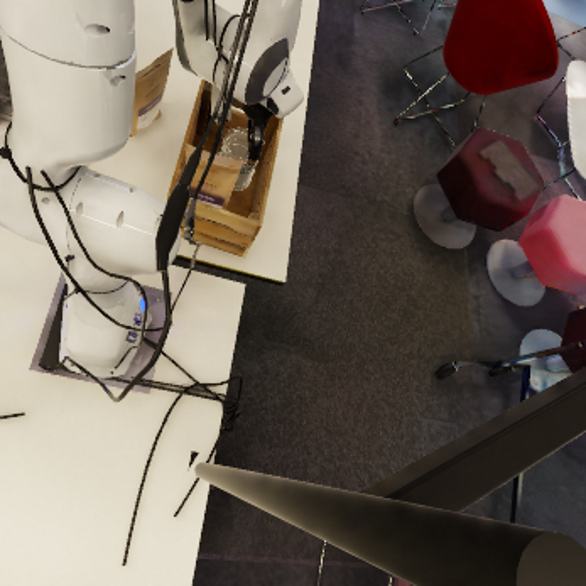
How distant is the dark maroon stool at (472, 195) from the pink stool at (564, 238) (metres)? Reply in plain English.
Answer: Going straight from the pink stool at (564, 238) to the dark maroon stool at (472, 195) covers 0.52 m.
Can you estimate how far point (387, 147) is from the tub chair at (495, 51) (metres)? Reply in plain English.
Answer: Going straight from the tub chair at (495, 51) to point (387, 147) covers 0.59 m.
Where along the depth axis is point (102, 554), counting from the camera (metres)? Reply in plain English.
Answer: Point (102, 554) has a depth from the camera of 0.54 m.
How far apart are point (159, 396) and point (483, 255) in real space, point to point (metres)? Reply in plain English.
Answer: Measured in 3D, the distance from point (159, 396) to point (483, 255) is 2.32 m.
